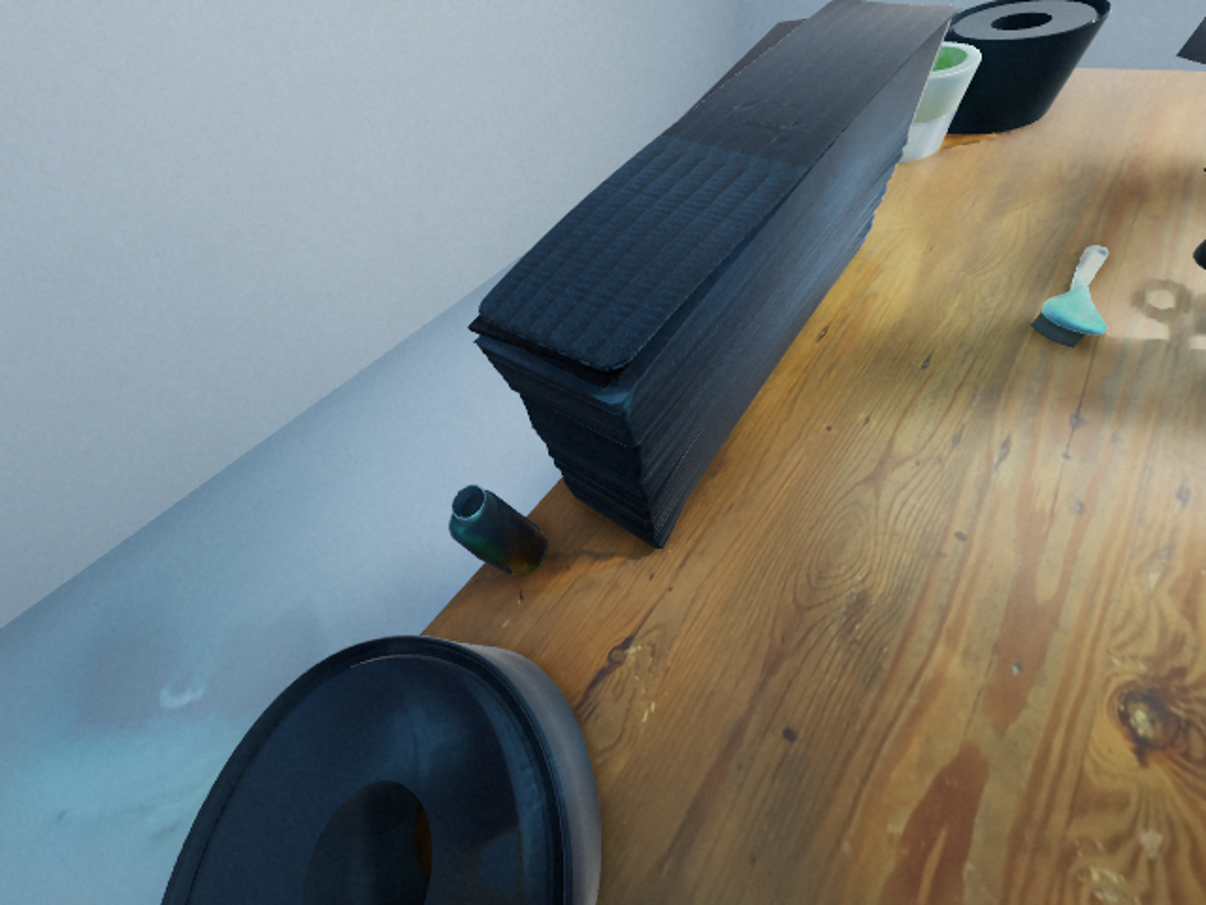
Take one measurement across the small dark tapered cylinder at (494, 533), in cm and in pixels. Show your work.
Real size ≈ 4.1 cm
Edges: (478, 557), (513, 509)
Size in the image = √((513 - 478)² + (557 - 509)²) = 59 px
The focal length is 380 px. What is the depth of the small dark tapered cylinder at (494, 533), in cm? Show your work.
Distance = focal length × real size / size in the image = 380 × 4.1 / 59 = 26.4 cm
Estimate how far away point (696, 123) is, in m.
0.238
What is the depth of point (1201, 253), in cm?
31.1
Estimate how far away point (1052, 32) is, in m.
0.439
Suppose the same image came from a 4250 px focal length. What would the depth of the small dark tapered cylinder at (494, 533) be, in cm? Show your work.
Distance = focal length × real size / size in the image = 4250 × 4.1 / 59 = 295.3 cm
